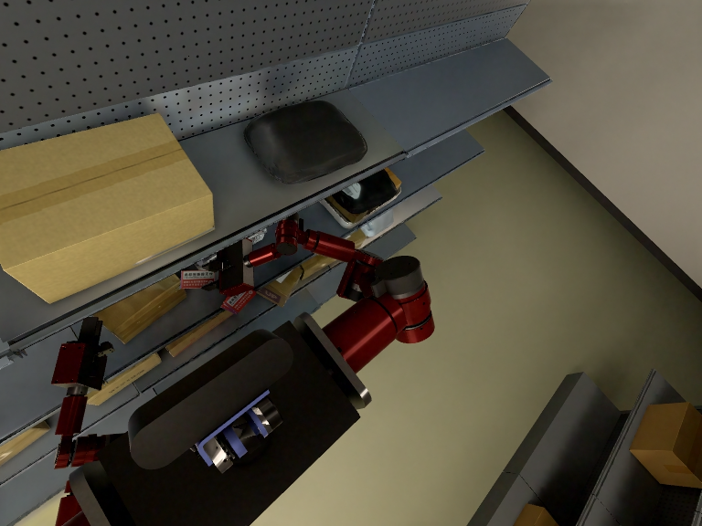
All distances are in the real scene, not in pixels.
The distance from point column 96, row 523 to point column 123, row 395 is 109 centimetres.
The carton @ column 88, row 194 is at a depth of 56 centimetres.
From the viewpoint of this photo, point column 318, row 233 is 95 centimetres away.
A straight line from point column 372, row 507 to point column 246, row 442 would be 198 centimetres long.
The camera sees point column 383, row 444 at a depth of 207 centimetres.
